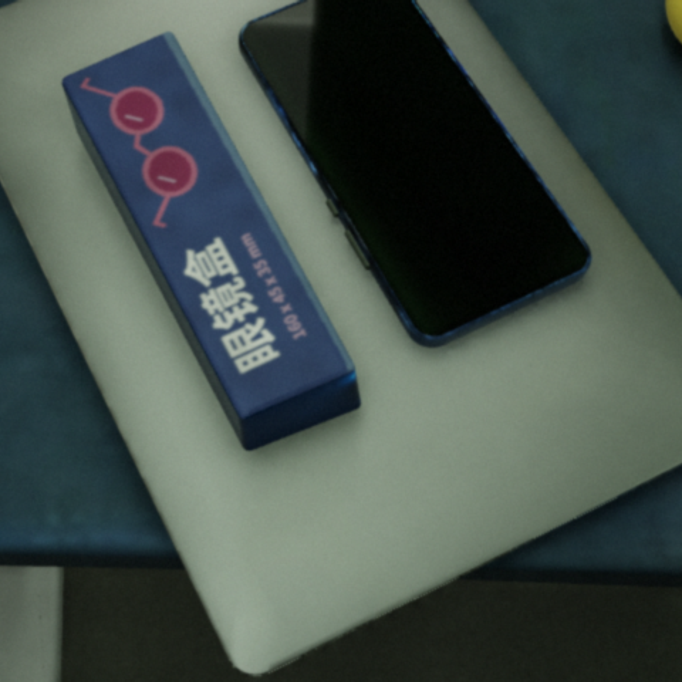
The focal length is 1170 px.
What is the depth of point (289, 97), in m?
0.468
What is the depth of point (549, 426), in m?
0.419
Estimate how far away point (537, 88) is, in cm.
49.1
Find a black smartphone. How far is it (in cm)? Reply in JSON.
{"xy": [496, 257], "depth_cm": 43.6}
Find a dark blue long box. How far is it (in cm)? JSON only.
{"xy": [250, 282], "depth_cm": 40.5}
